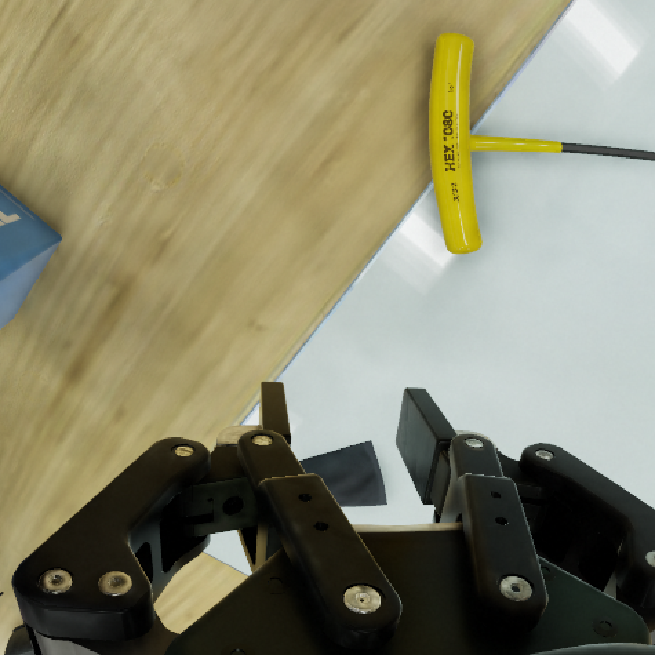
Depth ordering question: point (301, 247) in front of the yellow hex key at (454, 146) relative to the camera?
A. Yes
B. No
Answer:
B
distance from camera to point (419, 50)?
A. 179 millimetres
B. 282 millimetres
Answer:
A
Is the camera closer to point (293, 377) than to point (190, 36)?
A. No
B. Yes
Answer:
A
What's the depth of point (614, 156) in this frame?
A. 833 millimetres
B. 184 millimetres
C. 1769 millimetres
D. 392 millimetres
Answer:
B
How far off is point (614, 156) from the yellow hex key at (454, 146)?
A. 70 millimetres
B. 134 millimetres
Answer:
A
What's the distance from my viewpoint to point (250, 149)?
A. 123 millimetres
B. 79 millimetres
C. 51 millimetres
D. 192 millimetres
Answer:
D
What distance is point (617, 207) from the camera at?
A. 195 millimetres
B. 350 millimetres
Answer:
A
